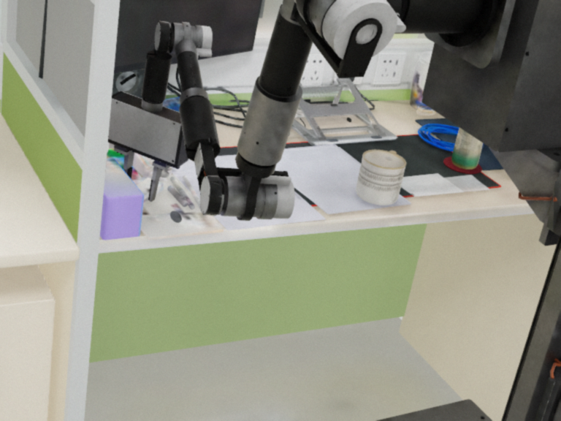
Find the depth of point x=506, y=115. (in meters)

It's about 1.35m away.

Tell me how much more distant the grey metal laptop stand at pixel x=322, y=110 is than the patterned cup at pixel x=380, y=186. (in meters)

Roughly 0.34m.

Estimate the real-world distance between the patterned cup at pixel x=380, y=186 and point x=422, y=84. (in meters)

About 0.60m apart.

What is the distance between the grey metal laptop stand at pixel x=322, y=110 and the black desk mat at pixel x=415, y=156, measured point to point, in meters?

They're about 0.24m apart.

How far back from the lens is the round red coaster at pixel x=478, y=169, in meters?

Looks like 2.23m.

Which is the closer of the two, point x=542, y=181 or the black desk mat at pixel x=415, y=156?

Point x=542, y=181, by the look of it.

For this photo, is point x=163, y=8 or point x=375, y=37 closer to the camera?

Point x=375, y=37 is closest.

Give me the depth of point x=470, y=180. (in meters)

Roughly 2.18m.

